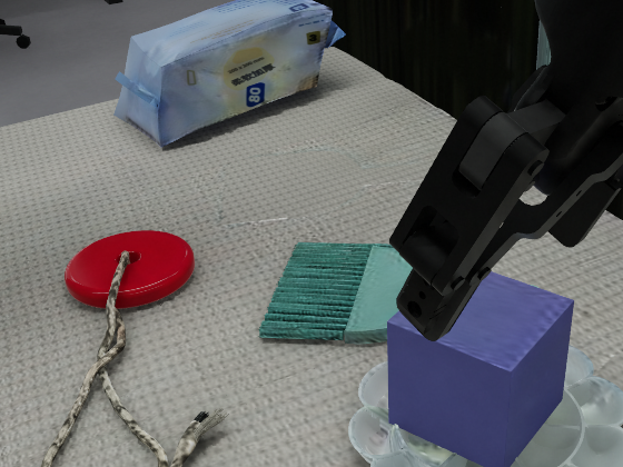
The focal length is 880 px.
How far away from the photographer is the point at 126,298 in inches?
25.03

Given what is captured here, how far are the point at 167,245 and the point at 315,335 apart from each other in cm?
16.7

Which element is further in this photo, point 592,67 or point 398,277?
point 398,277

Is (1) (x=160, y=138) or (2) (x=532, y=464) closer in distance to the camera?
(2) (x=532, y=464)

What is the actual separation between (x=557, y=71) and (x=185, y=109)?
0.678m

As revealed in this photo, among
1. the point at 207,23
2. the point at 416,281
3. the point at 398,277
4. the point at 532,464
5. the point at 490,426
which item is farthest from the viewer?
the point at 207,23

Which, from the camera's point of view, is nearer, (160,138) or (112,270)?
(112,270)

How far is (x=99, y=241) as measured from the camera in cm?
70.4

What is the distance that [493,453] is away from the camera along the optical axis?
1.460 feet

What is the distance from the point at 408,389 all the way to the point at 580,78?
0.253m

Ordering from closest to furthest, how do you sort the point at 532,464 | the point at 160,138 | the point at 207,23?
1. the point at 532,464
2. the point at 160,138
3. the point at 207,23

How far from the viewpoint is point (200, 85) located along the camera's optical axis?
898mm

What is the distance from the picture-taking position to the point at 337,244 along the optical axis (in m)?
0.683

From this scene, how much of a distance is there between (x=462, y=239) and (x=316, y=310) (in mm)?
355

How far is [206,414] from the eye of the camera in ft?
1.699

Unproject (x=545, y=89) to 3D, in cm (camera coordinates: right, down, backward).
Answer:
(6.8, -4.2, -25.6)

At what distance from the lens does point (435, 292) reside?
0.970 feet

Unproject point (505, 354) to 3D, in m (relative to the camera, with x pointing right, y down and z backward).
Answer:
(0.095, 0.059, -0.422)

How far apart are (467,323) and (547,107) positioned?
20.5cm

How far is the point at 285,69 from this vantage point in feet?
3.133

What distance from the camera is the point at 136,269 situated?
659 millimetres

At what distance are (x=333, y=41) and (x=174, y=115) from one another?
21.4cm

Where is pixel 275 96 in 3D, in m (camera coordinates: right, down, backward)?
(-0.039, -0.148, -0.955)
